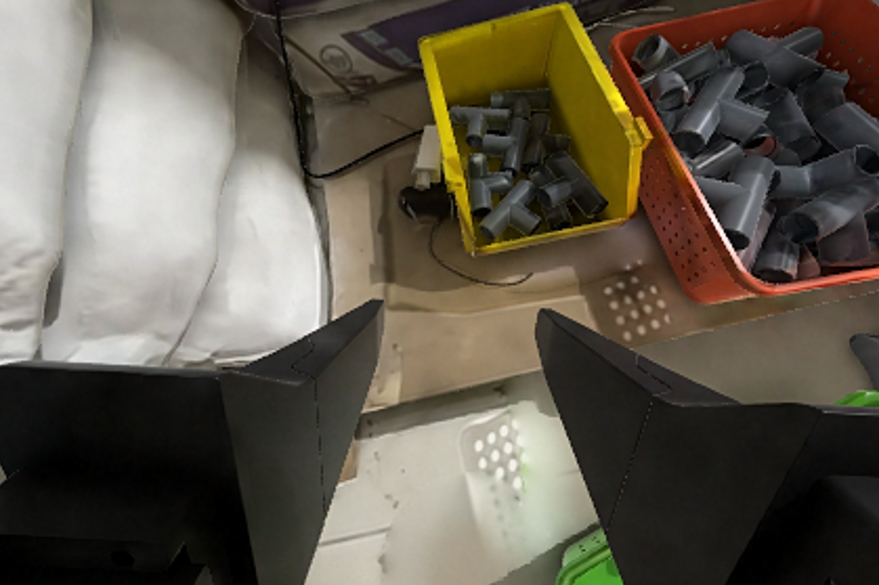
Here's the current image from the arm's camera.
**What left-right shift would put the TCP in line with the black plug adapter near (439, 210)?**
left: 0.007 m

**How far should the hand move laterally to line up with the yellow basket near (590, 89)?**
right: 0.122 m

**to reach the tee near (571, 177) do the jaws go right? True or false?**
true

**How distant is the spot at (24, 271) from the gripper fingertips?**
around 0.220 m

**Lateral shift needed to align the end effector with the spot at (804, 275)?**
right: 0.274 m

**In the gripper's frame, what's the up/down move from the current aim to the spot at (87, 30)?**
up: 0.124 m

